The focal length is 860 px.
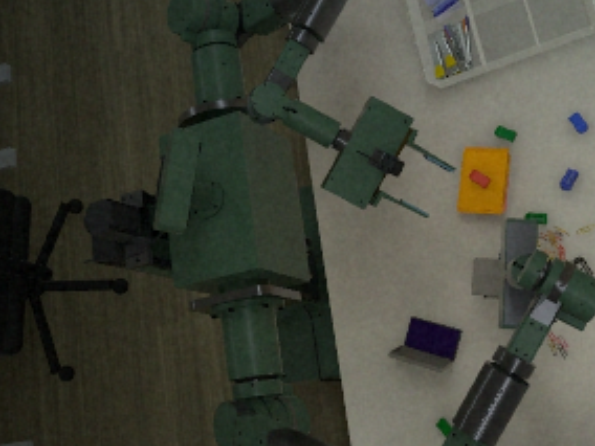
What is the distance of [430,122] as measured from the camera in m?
1.580

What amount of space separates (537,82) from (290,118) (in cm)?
50.2

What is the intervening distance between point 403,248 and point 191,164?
481 millimetres

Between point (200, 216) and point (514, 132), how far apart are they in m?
0.561

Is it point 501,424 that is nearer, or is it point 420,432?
point 501,424

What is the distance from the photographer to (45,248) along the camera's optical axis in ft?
9.342

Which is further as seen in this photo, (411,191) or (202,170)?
(411,191)

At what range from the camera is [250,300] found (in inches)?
55.11

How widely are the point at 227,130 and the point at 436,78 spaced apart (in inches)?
15.67

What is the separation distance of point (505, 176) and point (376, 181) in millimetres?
316

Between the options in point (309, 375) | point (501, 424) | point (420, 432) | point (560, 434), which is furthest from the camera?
point (309, 375)

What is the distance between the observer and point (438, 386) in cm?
149.1

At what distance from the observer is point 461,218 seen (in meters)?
1.525

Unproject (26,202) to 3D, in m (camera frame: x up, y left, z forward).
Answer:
(0.063, 0.809, 2.523)

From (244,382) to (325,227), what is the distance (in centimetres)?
36.9

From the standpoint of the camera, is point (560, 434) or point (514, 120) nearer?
point (560, 434)

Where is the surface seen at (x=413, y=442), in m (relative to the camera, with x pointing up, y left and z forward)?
(-0.381, -0.201, 1.492)

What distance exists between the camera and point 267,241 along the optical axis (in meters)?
1.407

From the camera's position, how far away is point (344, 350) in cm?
157.5

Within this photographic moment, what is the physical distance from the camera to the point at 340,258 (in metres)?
1.609

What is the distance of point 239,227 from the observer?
1.385 m

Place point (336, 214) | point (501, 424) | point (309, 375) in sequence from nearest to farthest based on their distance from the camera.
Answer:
point (501, 424)
point (336, 214)
point (309, 375)

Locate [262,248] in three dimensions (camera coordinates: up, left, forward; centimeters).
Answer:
(-4.1, 5.6, 138.7)
